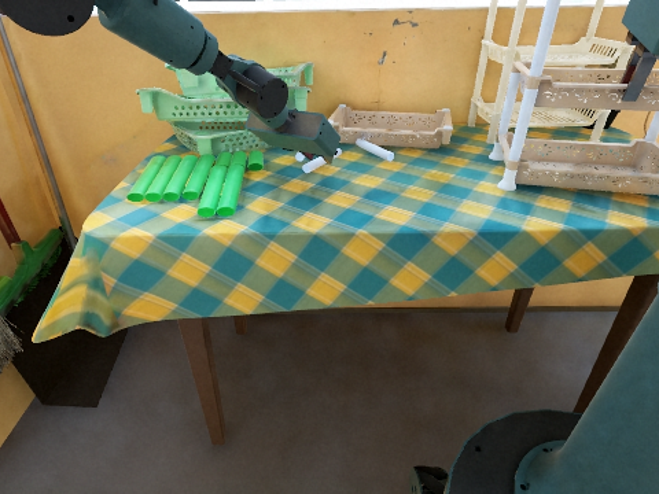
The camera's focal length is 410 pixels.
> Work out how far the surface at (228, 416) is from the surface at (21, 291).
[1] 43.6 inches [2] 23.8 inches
2
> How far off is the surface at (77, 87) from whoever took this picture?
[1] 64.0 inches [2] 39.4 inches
2
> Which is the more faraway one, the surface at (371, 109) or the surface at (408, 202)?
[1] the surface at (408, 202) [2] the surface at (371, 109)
2
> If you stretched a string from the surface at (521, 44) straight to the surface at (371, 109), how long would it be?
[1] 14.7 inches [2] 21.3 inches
1
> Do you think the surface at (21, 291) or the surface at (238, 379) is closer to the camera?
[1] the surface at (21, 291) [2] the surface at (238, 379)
1
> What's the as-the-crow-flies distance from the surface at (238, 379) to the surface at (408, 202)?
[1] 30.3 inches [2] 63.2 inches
1
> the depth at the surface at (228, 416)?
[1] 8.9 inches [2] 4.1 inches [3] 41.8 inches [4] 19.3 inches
3
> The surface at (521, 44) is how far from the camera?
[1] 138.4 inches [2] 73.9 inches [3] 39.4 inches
3
